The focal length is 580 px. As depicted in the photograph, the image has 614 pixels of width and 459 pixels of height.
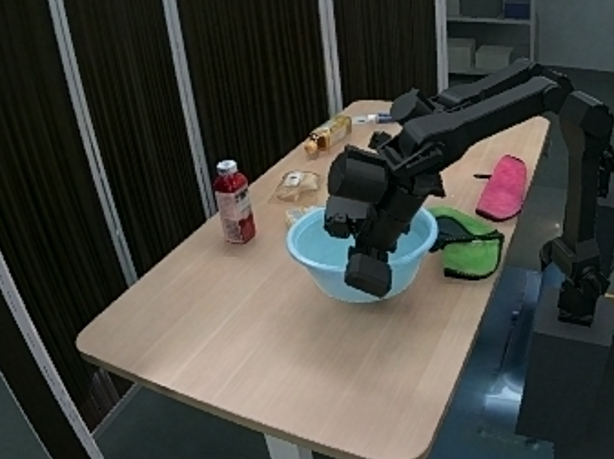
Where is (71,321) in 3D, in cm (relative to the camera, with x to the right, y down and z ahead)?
(-64.9, 25.0, 148.5)

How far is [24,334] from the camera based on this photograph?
0.794 m

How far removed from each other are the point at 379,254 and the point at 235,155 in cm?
143.5

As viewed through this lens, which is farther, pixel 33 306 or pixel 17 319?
pixel 33 306

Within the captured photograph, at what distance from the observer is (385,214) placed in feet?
2.481

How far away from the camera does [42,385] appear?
92.4cm

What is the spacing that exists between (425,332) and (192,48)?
1382 mm

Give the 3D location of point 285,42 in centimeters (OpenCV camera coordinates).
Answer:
(-8.2, -67.8, 201.9)

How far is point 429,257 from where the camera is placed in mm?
1151

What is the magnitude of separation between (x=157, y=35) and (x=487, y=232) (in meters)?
1.240

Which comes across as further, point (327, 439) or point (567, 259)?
point (567, 259)

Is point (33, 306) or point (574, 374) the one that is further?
point (33, 306)

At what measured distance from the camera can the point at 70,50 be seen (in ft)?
4.427

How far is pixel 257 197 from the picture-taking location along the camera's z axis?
4.822 feet

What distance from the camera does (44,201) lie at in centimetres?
135.9

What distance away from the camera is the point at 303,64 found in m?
2.081

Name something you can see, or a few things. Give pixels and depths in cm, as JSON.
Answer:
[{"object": "red juice bottle", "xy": [239, 197], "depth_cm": 122.2}, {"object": "pink cloth", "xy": [492, 208], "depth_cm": 125.5}, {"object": "green cloth", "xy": [476, 239], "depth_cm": 114.7}]

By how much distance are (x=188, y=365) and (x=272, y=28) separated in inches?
54.96
